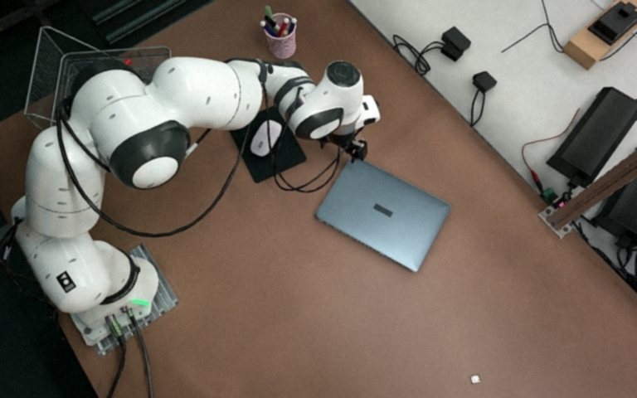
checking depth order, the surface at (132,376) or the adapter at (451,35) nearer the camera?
surface at (132,376)

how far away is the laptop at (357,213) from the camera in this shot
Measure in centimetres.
125

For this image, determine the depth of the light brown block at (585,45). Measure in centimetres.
140

